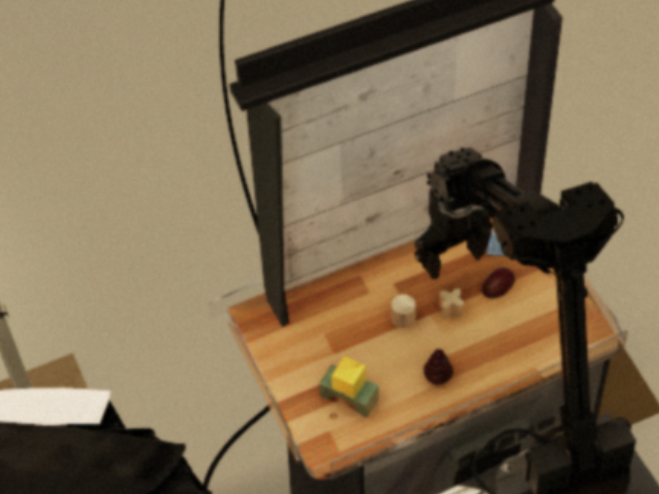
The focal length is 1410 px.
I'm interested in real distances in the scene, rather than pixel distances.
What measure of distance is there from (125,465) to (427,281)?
16.37 inches

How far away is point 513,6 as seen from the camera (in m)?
1.453

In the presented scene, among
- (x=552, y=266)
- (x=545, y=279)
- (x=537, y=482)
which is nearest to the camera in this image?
(x=552, y=266)

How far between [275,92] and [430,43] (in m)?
0.173

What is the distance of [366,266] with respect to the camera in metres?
1.711

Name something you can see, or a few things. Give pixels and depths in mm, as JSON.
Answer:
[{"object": "green arch block", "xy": [365, 400], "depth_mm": 1564}]

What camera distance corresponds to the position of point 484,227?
1.601 m

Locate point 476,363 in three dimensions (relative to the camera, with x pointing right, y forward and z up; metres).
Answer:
(0.170, 1.620, -0.135)

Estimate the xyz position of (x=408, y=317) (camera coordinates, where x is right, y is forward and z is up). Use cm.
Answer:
(9.2, 163.7, -8.3)

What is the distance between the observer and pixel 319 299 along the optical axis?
1684 mm

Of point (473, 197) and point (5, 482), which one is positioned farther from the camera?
point (5, 482)

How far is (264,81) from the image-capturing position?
140.1 centimetres

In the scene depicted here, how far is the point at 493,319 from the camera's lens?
165.6cm

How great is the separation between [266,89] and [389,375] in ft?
1.307

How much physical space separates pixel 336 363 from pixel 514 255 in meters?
0.451

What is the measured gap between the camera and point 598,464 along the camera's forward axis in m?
1.383

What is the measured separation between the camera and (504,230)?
122.9cm

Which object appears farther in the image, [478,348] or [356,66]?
[478,348]
